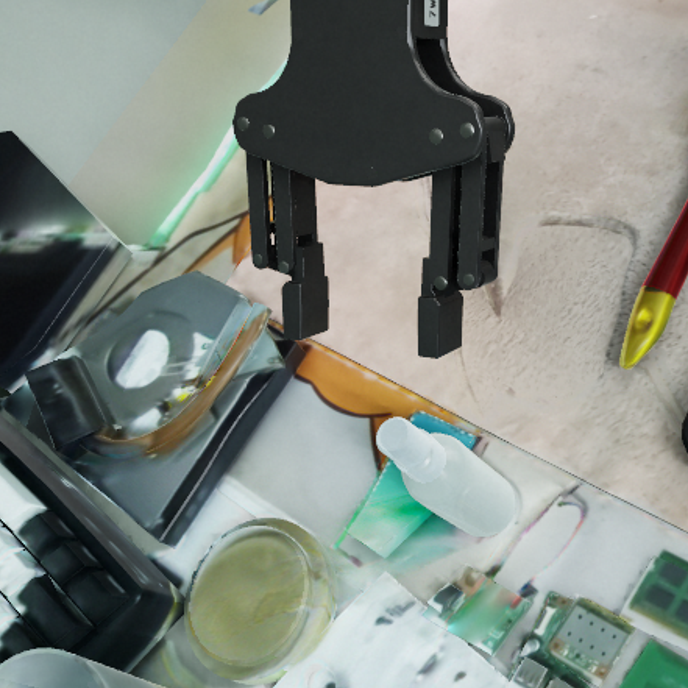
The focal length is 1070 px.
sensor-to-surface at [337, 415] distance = 22.7in.
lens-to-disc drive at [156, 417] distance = 23.9in.
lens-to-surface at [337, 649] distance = 20.0in.
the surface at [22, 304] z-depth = 27.4in.
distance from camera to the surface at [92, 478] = 24.0in.
